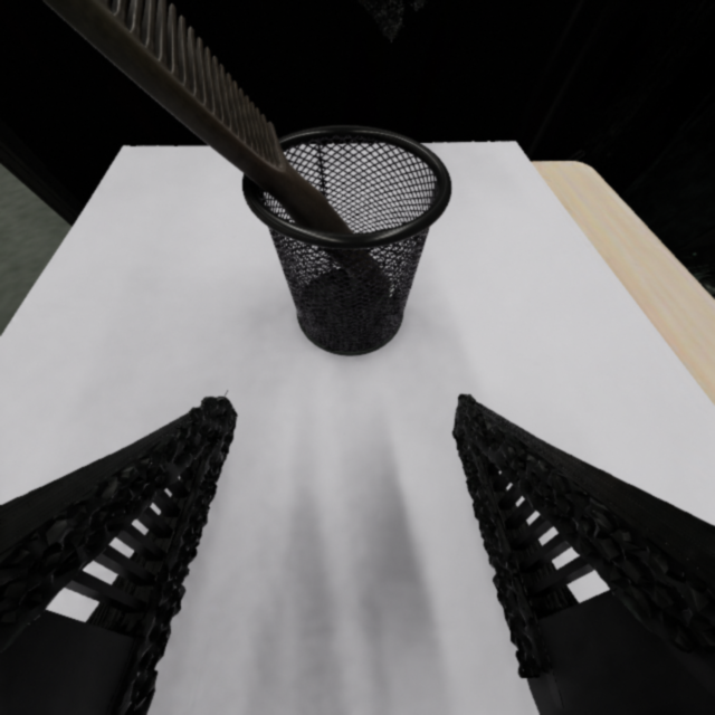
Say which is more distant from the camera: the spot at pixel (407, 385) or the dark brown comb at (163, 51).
spot at pixel (407, 385)
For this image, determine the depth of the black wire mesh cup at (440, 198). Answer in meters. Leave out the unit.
0.10
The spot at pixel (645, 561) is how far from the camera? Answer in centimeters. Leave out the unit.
4
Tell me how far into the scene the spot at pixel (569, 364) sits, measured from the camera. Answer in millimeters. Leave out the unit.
174
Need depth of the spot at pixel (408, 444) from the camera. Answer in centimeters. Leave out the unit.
15
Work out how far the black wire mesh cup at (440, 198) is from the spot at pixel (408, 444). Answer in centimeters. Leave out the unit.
13
